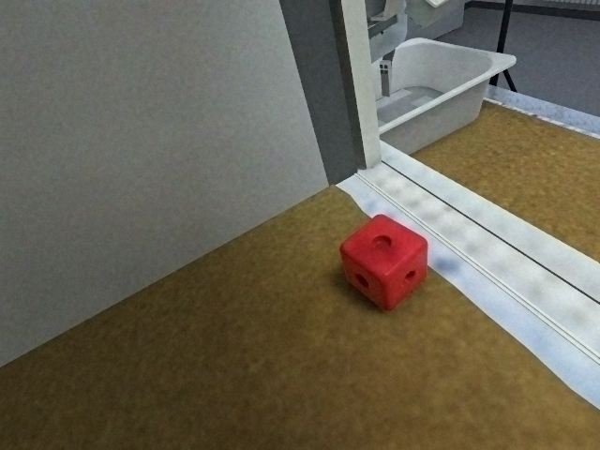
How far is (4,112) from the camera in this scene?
147mm

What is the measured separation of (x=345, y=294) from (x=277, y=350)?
4.9 cm

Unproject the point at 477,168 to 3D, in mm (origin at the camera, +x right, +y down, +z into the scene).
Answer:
(319, -102, 577)

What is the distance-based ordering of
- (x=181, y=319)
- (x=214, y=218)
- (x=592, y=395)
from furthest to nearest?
(x=214, y=218) → (x=181, y=319) → (x=592, y=395)

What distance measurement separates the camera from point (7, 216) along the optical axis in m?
0.171

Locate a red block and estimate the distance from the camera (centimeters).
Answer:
(371,259), 15.9 centimeters

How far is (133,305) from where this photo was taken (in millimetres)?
227

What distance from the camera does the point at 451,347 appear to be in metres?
0.153

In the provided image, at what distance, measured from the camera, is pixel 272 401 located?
6.19 inches

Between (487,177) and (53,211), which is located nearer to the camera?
(53,211)

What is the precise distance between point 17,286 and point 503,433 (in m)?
0.264

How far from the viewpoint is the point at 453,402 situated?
5.42 inches

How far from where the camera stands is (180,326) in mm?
203

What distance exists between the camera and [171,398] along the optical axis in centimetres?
17.2

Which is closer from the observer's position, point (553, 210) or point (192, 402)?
point (192, 402)

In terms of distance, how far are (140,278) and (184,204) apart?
0.217 feet

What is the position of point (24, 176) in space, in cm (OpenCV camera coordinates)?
(-14.1, -2.5, 16.5)

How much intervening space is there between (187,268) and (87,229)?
0.070 meters
